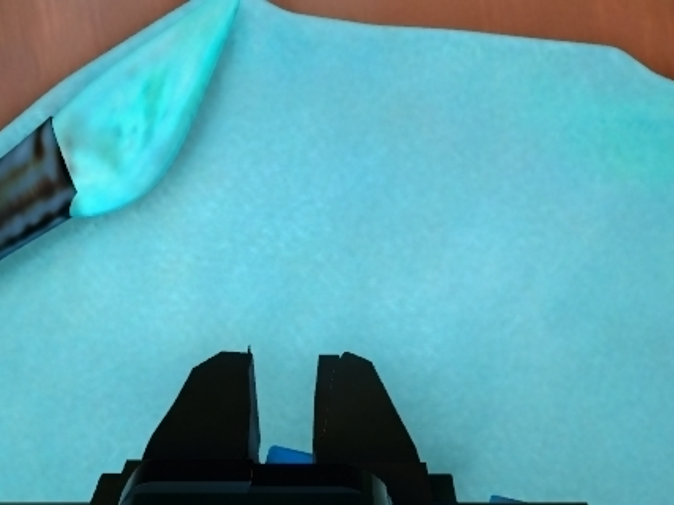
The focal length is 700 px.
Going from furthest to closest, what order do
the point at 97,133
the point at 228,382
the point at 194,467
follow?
the point at 97,133 > the point at 228,382 > the point at 194,467

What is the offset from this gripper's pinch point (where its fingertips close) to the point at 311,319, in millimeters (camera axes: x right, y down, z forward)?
(4, -11, 23)

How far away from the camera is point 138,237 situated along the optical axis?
0.549ft

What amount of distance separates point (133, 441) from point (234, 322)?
0.038m

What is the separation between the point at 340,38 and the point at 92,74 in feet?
0.191

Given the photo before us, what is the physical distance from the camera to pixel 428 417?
17.2 centimetres

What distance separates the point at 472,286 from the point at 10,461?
120 millimetres

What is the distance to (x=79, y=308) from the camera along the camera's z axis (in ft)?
0.550

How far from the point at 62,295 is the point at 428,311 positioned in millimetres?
88

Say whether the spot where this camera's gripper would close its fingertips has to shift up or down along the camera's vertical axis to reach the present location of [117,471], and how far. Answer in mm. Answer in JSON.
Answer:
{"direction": "down", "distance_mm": 26}

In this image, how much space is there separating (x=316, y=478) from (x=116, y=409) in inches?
4.32

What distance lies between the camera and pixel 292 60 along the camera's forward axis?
166 millimetres

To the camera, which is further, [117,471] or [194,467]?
[117,471]

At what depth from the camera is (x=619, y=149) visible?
17.0cm

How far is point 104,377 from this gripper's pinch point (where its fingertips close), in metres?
0.051

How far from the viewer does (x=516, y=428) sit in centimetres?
17.3

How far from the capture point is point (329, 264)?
169 millimetres

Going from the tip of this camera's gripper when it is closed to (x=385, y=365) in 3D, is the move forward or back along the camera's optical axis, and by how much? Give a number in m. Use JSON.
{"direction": "forward", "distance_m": 0.024}

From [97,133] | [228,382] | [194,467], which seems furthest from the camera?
[97,133]

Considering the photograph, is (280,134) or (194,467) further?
(280,134)

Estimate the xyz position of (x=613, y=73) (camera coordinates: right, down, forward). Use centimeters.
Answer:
(6.6, -4.3, 16.8)

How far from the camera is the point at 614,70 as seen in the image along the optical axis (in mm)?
168

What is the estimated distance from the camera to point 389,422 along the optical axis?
0.119 m

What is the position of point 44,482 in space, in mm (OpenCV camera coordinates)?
(-71, 56, 170)

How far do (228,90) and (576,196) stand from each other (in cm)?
8.7

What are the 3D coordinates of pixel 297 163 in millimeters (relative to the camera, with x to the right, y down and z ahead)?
(-9, -21, 168)
